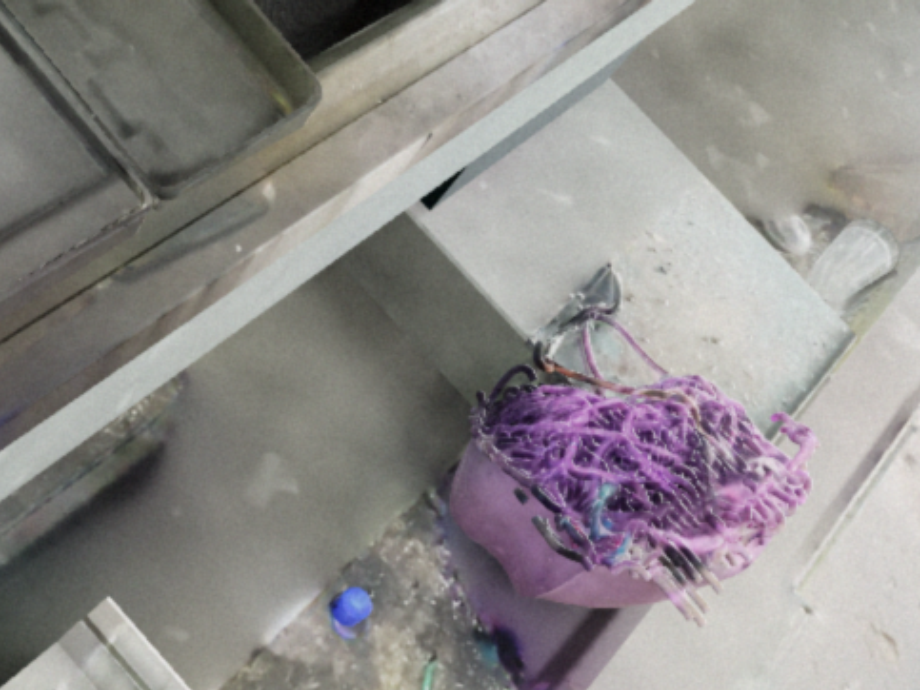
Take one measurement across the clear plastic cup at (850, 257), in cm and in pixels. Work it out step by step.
True size ≈ 6.6 cm
Edges: (838, 235), (866, 283)
Size in the image = √((866 - 838)² + (283 - 235)²) = 56 px
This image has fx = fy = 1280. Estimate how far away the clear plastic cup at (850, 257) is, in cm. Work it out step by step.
Distance from the camera = focal length × true size / size in the image = 1280 × 6.6 / 56 = 150.9 cm
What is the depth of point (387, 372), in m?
1.198
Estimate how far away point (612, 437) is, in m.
1.035
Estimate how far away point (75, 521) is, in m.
1.010
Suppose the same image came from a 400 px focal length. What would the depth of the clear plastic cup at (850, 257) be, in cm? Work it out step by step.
Distance from the camera = focal length × true size / size in the image = 400 × 6.6 / 56 = 47.1 cm
